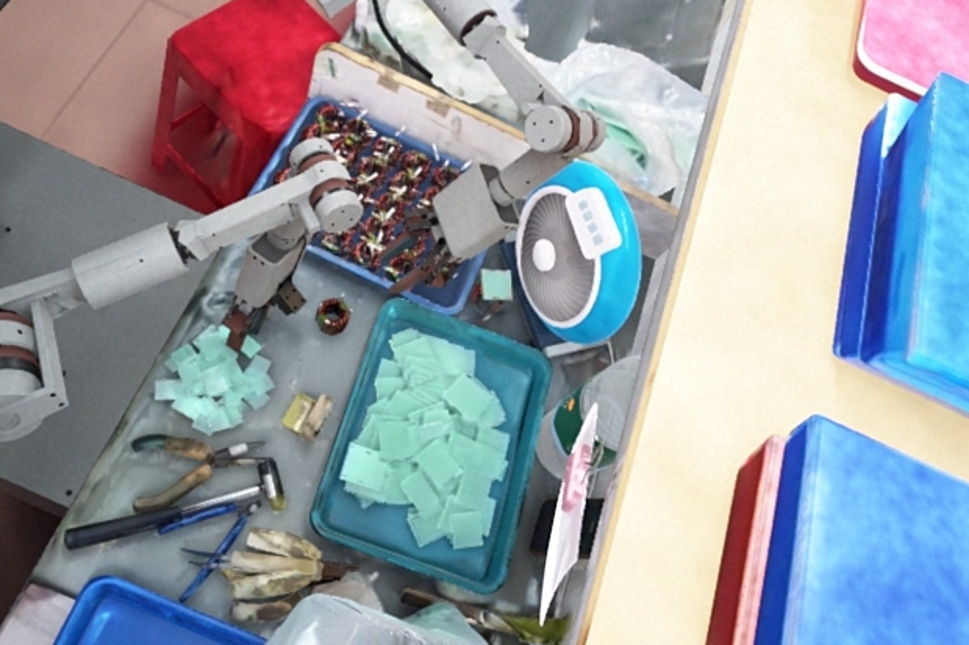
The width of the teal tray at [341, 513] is 0.25 metres.
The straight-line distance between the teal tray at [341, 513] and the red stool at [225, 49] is 0.98 metres.
